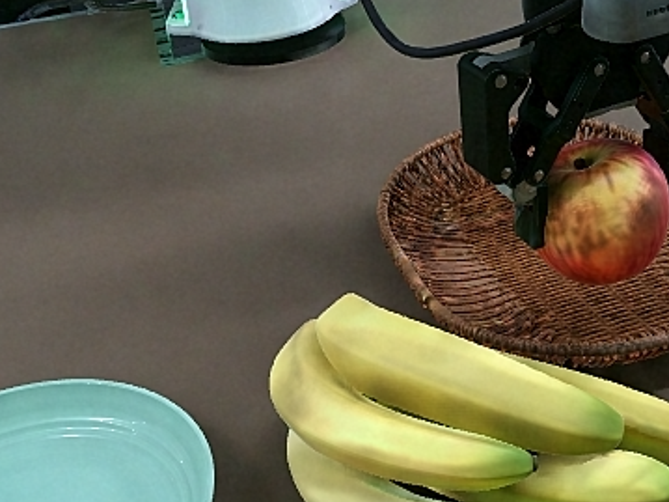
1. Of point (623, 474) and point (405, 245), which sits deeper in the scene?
point (405, 245)
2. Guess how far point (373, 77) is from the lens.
40.3 inches
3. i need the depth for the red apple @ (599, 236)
22.0 inches
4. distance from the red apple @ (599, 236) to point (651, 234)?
1.1 inches
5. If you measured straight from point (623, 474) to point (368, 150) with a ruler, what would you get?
17.3 inches
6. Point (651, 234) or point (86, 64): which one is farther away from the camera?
point (86, 64)
